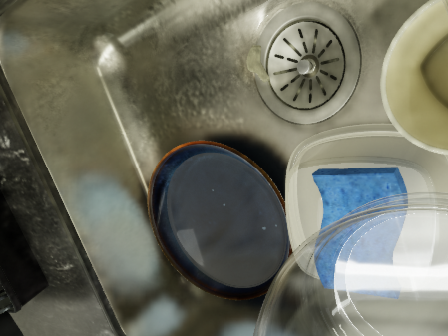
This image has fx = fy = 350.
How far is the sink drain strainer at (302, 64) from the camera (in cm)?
37.3
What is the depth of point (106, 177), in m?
0.450
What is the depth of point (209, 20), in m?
0.377
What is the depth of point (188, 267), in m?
0.507
